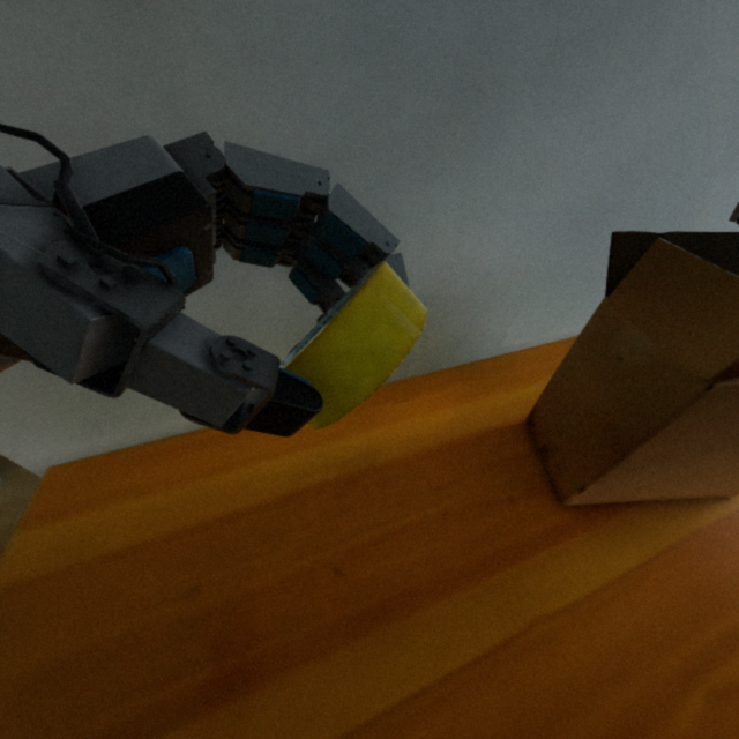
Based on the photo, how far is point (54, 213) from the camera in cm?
8.8

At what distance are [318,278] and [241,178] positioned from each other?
0.09 m

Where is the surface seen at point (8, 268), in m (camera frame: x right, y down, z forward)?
(-0.096, -0.027, 0.074)

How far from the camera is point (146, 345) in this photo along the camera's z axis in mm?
88

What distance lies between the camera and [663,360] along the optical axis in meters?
0.23

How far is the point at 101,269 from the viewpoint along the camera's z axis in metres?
0.09

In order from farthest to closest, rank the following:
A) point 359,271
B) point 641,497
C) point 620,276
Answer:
point 641,497 > point 620,276 > point 359,271

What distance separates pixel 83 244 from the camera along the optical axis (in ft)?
0.28

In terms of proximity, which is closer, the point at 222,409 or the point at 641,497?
the point at 222,409

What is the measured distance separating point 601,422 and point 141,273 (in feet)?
1.26

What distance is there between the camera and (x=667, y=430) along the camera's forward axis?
232 mm

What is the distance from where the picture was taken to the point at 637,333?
252mm

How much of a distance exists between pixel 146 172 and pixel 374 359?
0.14 metres

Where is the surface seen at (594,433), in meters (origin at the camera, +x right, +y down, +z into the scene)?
(0.241, 0.069, 0.299)

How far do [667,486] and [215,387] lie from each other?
0.47m

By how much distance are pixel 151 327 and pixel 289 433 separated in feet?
0.22

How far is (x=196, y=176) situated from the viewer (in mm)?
145

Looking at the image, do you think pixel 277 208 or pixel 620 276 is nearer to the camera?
pixel 277 208

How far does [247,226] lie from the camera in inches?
7.47

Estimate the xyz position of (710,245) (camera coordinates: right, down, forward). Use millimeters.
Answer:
(347, -126, 283)

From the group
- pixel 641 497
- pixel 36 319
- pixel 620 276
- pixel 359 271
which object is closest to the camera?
pixel 36 319

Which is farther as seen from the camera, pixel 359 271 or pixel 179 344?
pixel 359 271

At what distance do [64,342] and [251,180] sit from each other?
0.13 m
